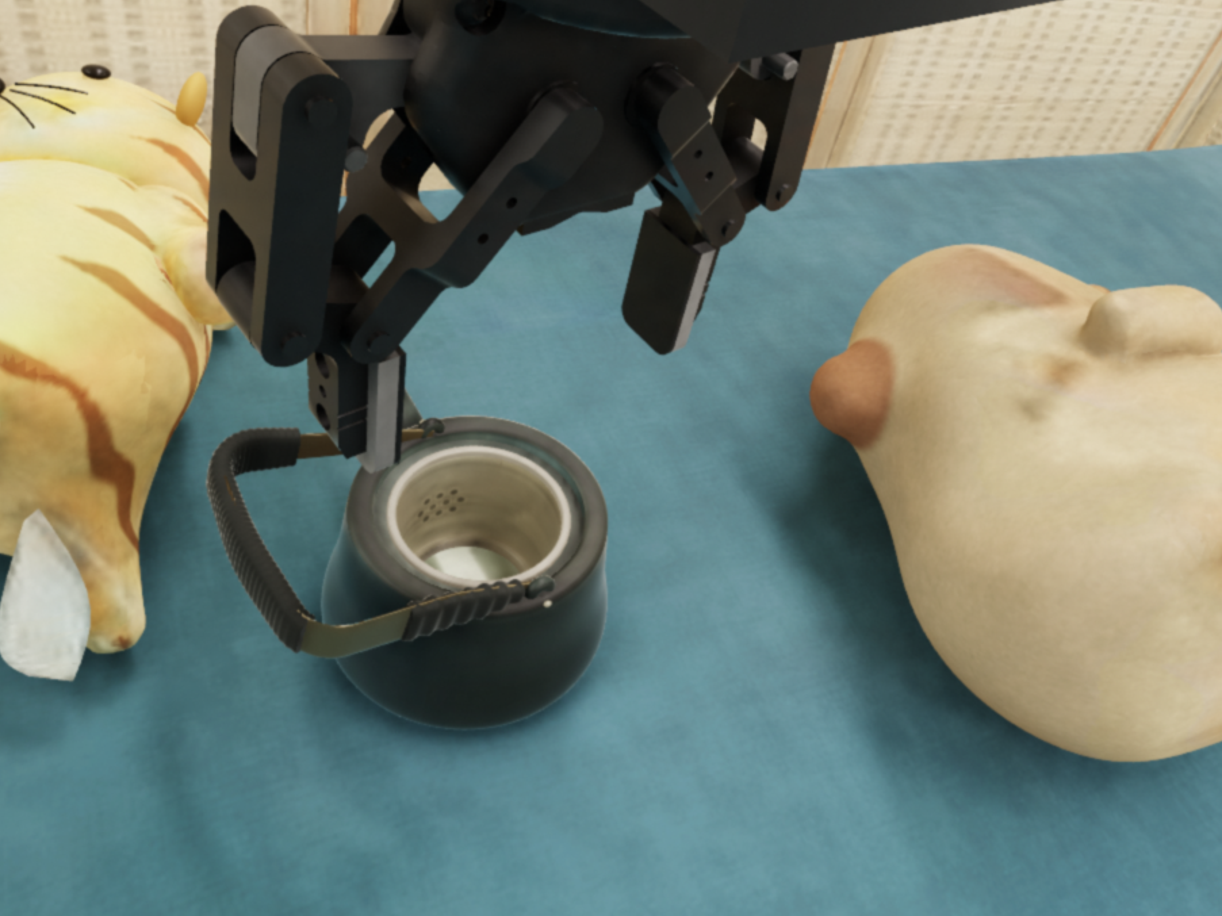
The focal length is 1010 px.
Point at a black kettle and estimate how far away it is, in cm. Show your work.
Location: (370, 587)
Edges: (257, 607), (607, 517)
Size in pixels = sqrt((607 - 257)**2 + (607 - 517)**2) = 361 px
True size ~ 10.8 cm
Distance from the camera = focal length * true size / size in pixels = 1010 * 10.8 / 361 = 30.2 cm
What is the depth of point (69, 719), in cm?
30.1
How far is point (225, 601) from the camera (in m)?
0.339
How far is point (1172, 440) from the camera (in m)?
0.304
